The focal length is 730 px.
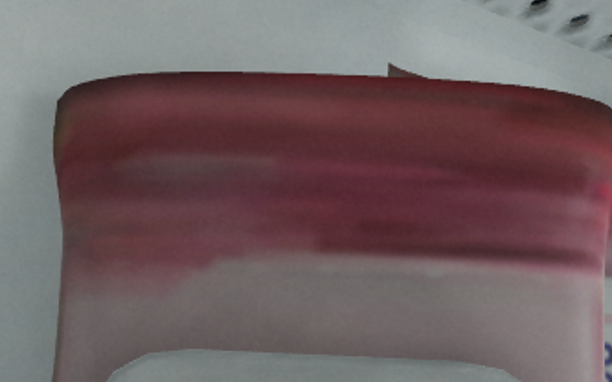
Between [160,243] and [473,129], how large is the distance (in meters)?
0.056

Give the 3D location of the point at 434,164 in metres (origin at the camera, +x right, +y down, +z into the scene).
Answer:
(0.021, -0.004, 0.121)

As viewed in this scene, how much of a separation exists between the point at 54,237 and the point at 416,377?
0.071 m

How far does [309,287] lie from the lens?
0.110 m

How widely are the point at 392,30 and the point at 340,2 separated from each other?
0.045ft

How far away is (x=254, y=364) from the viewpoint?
105 millimetres

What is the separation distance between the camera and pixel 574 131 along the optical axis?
0.415ft

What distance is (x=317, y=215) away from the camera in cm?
11.5

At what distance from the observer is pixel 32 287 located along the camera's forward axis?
13.0 cm

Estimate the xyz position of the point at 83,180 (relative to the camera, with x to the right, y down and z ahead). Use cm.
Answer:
(-3.7, -0.1, 12.2)

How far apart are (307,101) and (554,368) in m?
0.059

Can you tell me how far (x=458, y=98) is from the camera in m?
0.127

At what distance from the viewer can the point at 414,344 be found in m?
0.108

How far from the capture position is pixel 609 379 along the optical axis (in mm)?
138

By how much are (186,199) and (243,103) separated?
0.82 inches

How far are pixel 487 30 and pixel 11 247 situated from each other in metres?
0.120

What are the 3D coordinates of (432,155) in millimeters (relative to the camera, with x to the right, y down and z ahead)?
(21, -6, 123)

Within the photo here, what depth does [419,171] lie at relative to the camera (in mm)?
120
